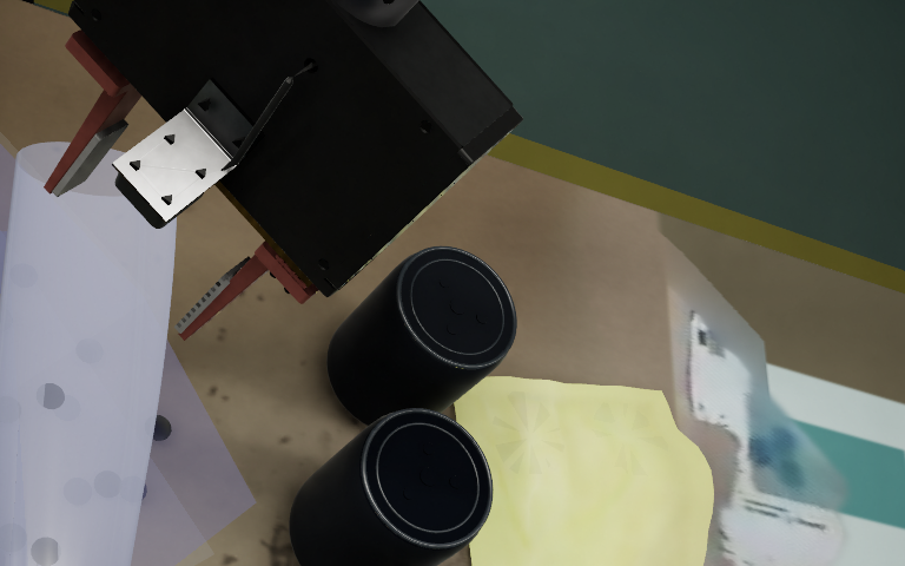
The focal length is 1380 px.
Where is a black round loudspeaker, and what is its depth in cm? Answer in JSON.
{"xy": [422, 488], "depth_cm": 61.5}
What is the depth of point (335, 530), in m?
0.624
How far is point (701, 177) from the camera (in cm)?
210.6
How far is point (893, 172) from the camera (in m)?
2.351
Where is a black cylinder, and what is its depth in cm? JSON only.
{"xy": [454, 327], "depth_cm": 66.4}
